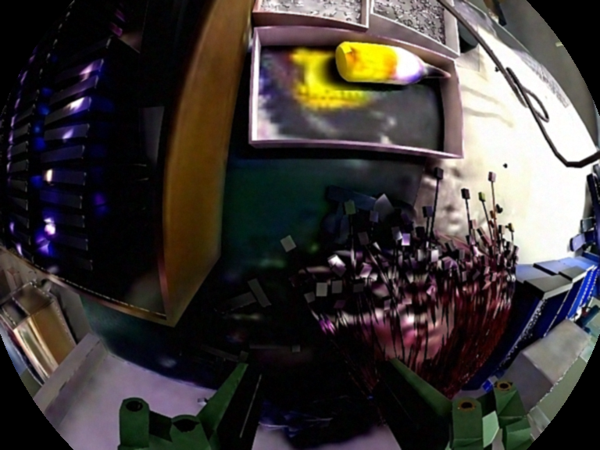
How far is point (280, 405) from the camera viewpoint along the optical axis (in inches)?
6.09

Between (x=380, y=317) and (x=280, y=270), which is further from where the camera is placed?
(x=280, y=270)

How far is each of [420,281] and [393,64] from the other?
0.404 feet

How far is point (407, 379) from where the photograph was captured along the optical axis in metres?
0.071

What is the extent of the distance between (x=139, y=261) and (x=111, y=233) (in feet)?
0.086

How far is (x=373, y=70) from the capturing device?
0.097m

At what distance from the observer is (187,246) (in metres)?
0.084

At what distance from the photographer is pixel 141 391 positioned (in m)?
0.150

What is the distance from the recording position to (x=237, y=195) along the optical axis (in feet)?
0.454

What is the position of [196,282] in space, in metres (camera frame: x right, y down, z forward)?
(-0.052, 0.029, 0.099)

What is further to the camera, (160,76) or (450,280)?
(450,280)

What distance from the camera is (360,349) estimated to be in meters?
0.110

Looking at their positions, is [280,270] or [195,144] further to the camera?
[280,270]

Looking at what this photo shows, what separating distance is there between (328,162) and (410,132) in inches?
2.45

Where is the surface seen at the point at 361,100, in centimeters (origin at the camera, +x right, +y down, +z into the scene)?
(3.9, -7.9, 12.1)

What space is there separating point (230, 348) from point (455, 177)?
238 mm

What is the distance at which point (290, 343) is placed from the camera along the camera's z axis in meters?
0.161
